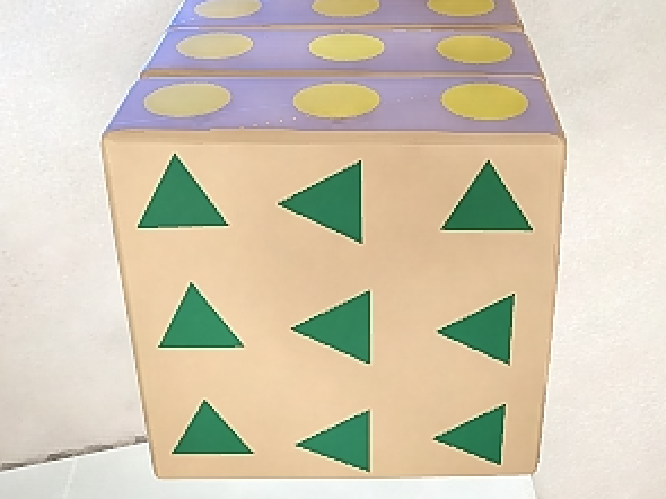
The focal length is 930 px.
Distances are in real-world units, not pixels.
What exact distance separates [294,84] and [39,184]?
0.473ft

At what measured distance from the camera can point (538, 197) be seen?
11.4 cm

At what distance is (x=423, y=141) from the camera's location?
0.111 meters

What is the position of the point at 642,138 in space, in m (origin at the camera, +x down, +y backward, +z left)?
(-0.028, -0.235, -0.080)

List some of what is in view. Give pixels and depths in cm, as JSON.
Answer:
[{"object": "puzzle cube", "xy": [342, 267], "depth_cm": 12.1}]

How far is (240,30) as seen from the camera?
0.142 meters

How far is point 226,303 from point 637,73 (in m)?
0.144

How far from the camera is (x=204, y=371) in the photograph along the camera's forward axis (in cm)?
13.1

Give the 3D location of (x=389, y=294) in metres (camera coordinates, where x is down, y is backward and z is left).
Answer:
(0.006, -0.123, -0.007)

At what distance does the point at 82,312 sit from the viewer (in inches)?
10.71

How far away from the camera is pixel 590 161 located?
23.9 centimetres

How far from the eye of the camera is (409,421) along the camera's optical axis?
13.5 centimetres

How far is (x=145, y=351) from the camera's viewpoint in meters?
0.130

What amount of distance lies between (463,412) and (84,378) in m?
0.178

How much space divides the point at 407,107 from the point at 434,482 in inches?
8.13
